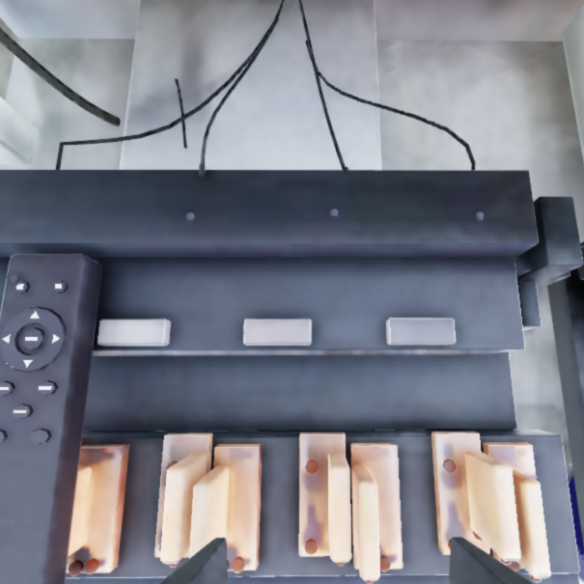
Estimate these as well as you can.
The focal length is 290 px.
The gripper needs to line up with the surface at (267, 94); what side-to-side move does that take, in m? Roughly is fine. Just about 0.05 metres to the left.
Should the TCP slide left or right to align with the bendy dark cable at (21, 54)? The answer is left.
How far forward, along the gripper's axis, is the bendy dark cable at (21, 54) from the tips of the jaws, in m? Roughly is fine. Around 0.16 metres forward.
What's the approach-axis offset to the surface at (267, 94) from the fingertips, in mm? 207 millimetres along the approach axis.
